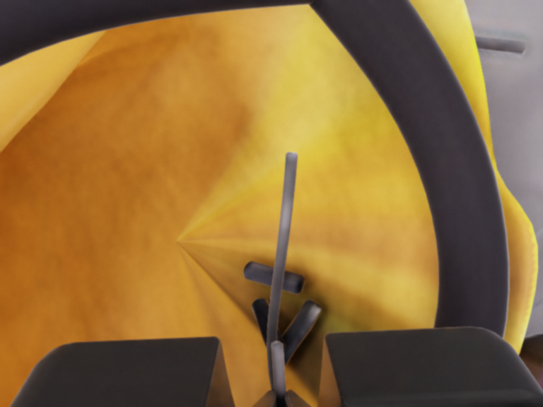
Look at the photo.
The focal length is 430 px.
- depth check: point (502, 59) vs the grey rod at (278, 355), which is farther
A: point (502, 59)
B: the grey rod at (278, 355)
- A
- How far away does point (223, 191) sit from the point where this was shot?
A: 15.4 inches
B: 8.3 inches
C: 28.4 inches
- B
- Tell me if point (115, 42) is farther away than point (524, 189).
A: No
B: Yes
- A
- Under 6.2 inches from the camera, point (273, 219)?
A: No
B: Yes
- A
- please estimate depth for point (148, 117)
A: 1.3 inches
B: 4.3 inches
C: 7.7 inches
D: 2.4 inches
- C
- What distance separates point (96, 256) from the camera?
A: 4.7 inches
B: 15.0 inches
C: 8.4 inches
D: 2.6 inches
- C
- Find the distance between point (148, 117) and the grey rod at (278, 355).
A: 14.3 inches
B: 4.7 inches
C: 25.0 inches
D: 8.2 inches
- B
